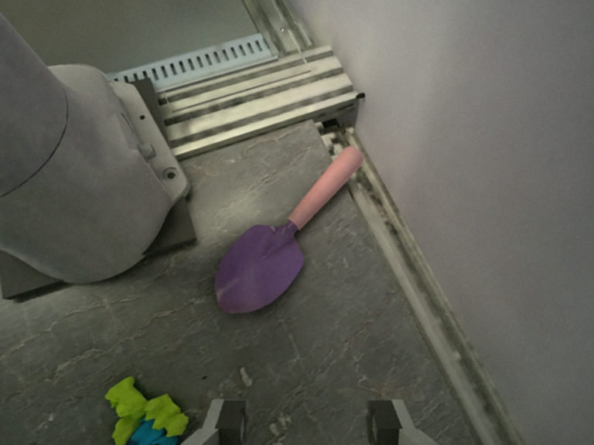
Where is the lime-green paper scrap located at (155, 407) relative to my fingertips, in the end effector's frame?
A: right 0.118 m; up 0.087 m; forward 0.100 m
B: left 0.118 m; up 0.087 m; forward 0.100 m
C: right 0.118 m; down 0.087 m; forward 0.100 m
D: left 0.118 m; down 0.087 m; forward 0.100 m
D
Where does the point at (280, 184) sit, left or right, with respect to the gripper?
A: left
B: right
A
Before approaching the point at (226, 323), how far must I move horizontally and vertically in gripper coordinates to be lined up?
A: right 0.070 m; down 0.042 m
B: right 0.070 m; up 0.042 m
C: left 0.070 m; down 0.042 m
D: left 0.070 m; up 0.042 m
C
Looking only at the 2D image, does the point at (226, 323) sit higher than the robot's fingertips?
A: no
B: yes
B
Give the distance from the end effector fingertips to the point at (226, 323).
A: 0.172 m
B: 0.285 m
A
